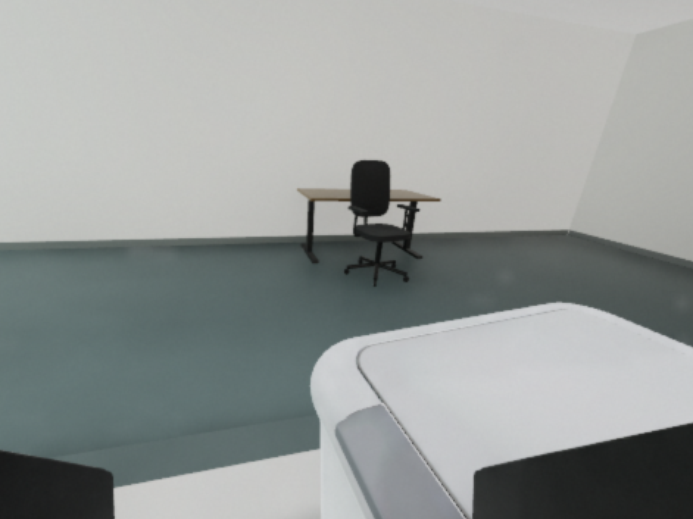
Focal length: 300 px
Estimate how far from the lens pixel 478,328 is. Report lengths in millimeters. 209 millimeters
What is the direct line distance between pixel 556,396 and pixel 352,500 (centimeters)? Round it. 11 centimeters
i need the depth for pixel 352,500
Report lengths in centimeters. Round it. 13 centimeters
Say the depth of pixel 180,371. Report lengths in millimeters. 1588 millimeters
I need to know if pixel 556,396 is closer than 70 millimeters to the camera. no
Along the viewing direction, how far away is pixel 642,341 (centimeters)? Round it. 22 centimeters
